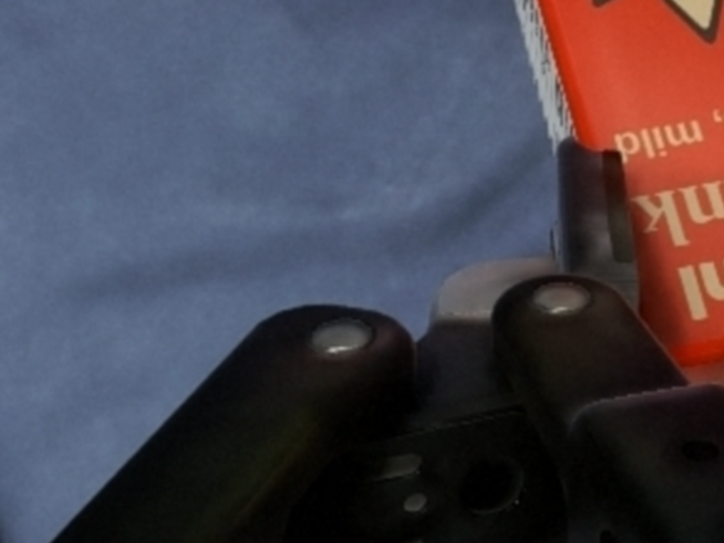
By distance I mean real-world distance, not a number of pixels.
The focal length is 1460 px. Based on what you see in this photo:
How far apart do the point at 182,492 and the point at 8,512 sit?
0.20 meters

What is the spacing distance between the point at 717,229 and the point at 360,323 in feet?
0.16

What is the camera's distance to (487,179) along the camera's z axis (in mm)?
277

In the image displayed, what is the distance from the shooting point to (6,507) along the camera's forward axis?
0.965 feet

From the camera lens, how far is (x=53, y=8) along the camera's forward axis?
0.28 meters

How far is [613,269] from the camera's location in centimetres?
13.1

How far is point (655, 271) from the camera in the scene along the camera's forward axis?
0.15 m

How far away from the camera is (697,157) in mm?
154

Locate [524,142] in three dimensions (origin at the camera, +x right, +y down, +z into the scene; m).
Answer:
(0.031, -0.024, 0.275)

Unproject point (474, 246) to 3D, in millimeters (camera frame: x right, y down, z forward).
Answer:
(22, -5, 279)

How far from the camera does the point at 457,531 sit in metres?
0.12

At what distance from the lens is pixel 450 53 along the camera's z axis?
278mm

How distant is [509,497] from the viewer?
0.12 m

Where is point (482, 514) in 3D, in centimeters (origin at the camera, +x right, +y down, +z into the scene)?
(1.0, 2.0, 12.4)
